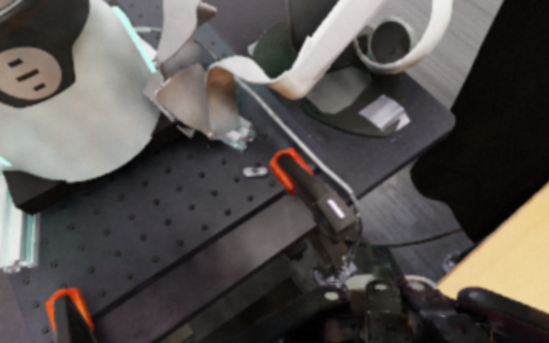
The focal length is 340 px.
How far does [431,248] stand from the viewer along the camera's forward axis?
3.676 ft

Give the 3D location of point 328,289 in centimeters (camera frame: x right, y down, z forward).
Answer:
(2.0, 4.3, 11.8)

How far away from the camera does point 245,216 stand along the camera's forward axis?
0.33 meters

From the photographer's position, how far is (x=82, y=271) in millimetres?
314

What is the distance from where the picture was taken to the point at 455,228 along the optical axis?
1.15 metres

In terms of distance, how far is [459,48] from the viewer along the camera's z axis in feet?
5.08

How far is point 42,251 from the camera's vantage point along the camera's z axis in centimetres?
32.7

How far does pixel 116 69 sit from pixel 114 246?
15.5cm

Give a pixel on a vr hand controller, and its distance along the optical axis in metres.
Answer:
(386, 51), 0.337 metres

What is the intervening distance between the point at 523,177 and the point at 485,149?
0.12 meters

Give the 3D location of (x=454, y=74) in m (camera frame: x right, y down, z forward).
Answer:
(0.802, -0.405, 1.479)

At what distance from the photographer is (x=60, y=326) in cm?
26.8

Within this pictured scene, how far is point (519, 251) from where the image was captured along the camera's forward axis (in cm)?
27.9
